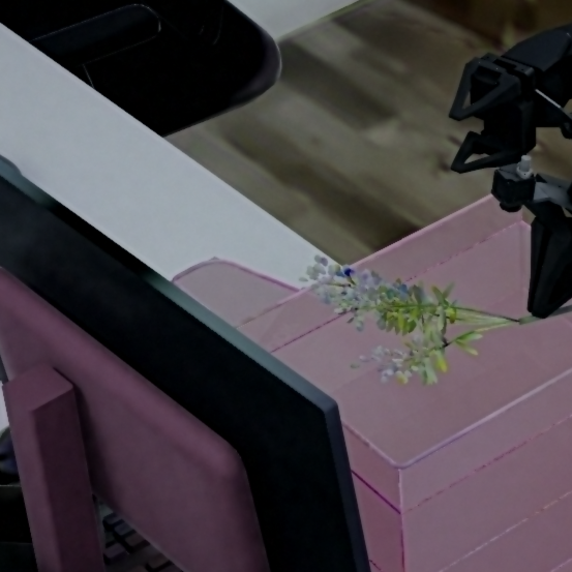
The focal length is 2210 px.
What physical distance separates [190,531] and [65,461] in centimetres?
12.6

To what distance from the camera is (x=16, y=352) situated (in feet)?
6.061

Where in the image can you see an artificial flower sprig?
[399, 301]

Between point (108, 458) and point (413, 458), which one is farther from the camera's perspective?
point (108, 458)

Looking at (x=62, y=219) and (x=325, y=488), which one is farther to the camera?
(x=62, y=219)

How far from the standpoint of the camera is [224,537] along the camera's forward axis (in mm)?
1682

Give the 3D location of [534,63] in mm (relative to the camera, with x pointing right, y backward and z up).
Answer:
(265, -2366, 238)

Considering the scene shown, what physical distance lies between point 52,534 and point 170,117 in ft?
4.352

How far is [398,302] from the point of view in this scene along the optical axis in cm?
175.3

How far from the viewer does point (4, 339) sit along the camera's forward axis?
6.082 ft

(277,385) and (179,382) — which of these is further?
(179,382)

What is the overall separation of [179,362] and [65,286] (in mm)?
157

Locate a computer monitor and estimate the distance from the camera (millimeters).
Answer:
(272, 494), 1659 millimeters

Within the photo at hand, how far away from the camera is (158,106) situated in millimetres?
3064

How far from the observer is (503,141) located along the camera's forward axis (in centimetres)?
238.3

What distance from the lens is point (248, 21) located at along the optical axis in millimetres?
3222

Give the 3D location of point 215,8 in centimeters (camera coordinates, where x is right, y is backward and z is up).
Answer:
(-9.7, -304.5, 38.2)

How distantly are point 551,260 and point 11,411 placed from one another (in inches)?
17.65

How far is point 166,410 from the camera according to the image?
1.667 metres
